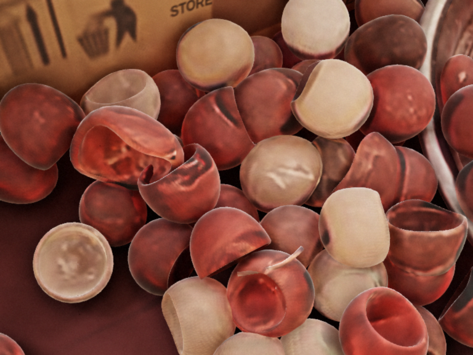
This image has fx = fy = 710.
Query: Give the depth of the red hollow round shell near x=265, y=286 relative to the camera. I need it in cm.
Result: 27.5
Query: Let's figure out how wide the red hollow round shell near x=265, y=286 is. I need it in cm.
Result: 3.3
